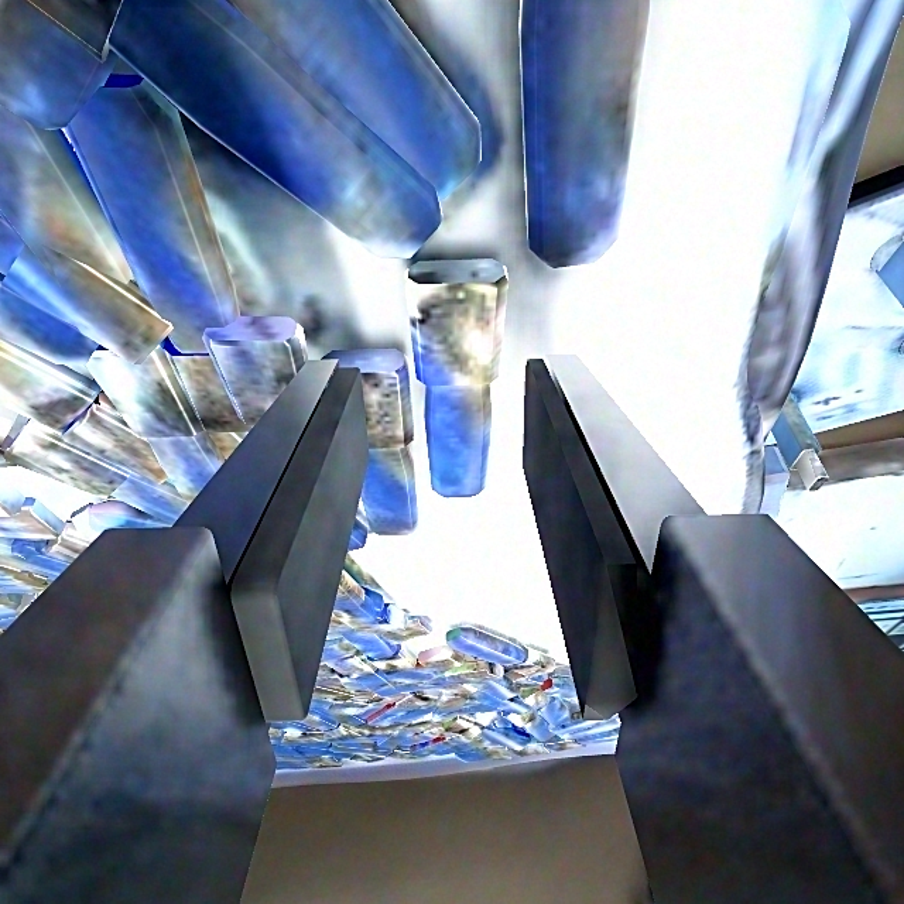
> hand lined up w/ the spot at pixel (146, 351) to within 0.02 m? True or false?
False
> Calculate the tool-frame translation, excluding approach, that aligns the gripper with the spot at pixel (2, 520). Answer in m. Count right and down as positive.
-0.094, 0.038
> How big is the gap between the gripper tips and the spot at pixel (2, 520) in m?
0.105
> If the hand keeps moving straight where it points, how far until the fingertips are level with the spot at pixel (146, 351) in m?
0.007
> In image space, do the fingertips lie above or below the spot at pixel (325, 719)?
Above
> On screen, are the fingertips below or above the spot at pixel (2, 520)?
Above
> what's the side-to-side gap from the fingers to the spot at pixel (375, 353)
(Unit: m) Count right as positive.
-0.011
